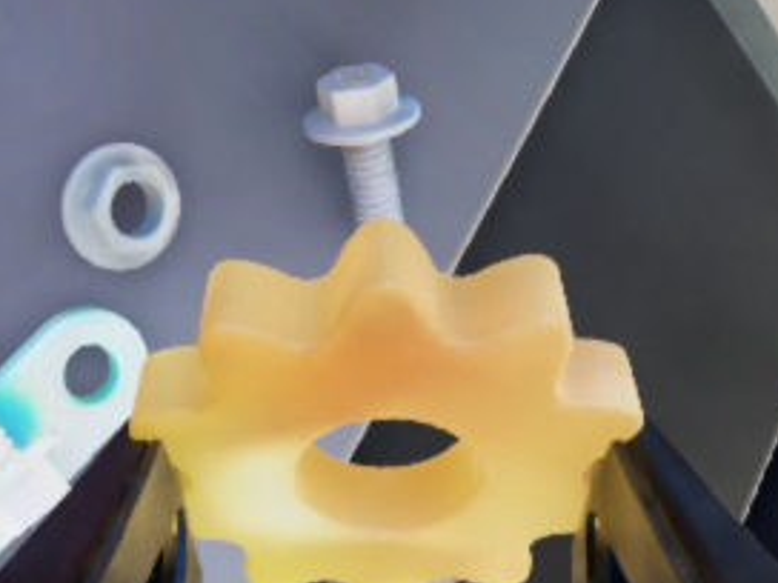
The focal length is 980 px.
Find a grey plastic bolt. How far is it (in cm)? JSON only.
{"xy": [361, 135], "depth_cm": 25.8}
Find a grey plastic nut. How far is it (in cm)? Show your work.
Pixel: (118, 252)
Edges: (77, 249), (164, 162)
Size in the image = sqrt((164 - 77)^2 + (249 - 162)^2) = 123 px
Real size ≈ 3.3 cm
Distance from the camera = focal length * real size / size in the image = 980 * 3.3 / 123 = 26.3 cm
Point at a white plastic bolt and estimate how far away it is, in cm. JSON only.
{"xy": [7, 478], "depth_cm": 20.2}
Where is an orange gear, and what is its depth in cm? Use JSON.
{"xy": [401, 338], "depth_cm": 8.8}
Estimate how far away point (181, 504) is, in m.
0.102
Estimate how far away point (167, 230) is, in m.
0.246
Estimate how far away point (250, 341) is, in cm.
8.8
